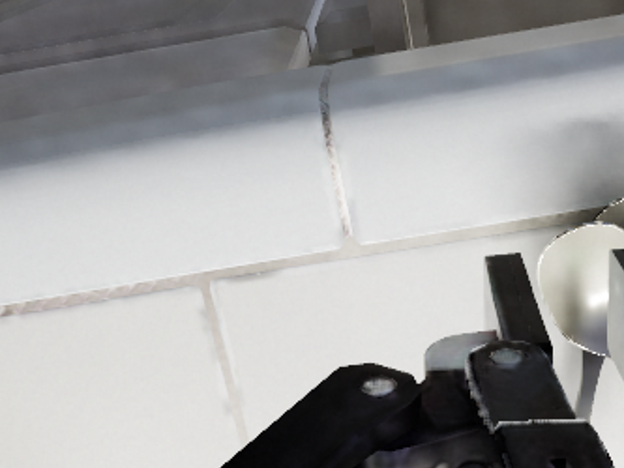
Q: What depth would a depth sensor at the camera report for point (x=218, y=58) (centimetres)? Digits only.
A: 37.8
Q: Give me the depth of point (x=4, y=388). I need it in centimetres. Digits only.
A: 26.6
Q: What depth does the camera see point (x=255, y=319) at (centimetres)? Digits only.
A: 25.4
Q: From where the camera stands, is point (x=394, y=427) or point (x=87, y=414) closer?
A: point (x=394, y=427)
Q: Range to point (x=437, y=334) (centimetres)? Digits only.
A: 25.3
